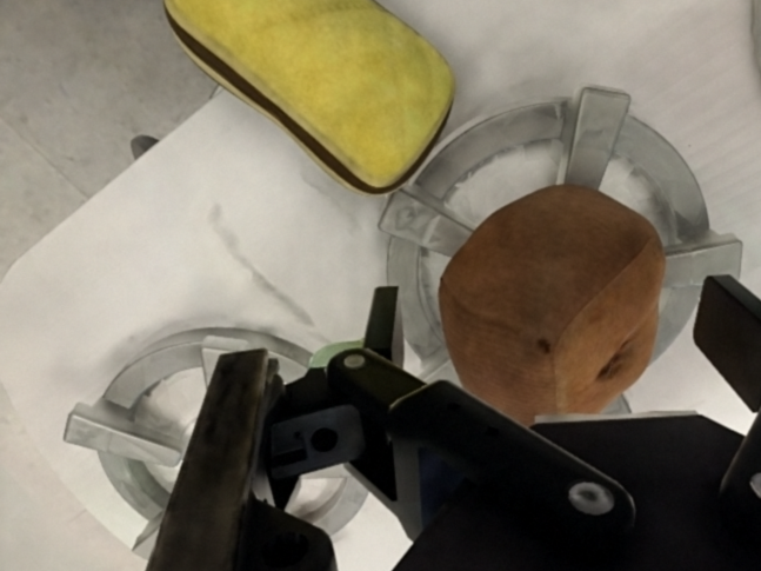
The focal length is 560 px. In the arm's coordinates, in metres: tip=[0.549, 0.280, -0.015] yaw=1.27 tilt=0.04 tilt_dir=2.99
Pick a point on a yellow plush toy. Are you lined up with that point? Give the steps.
Yellow plush toy: pixel (307, 77)
Spot straight below the gripper: (519, 242)
Gap right in the picture ≈ -0.065 m
Gap up in the picture ≈ 0.061 m
Picture right, in the arm's axes = (cos(yaw), sin(yaw)) = (cos(1.27), sin(1.27)) = (0.296, 0.955)
Picture up, in the arm's axes = (-sin(yaw), cos(yaw)) = (-0.955, 0.296)
Move = gap right × picture right + gap up × picture up = -0.065 × (0.296, 0.955) + 0.061 × (-0.955, 0.296) = (-0.077, -0.044) m
Target = tip + move = (0.549, 0.280) + (-0.077, -0.044) = (0.472, 0.236) m
Distance to move = √((-0.077)² + (-0.044)²) = 0.089 m
Lined up (within 0.02 m)? 0.089 ≥ 0.02, so no
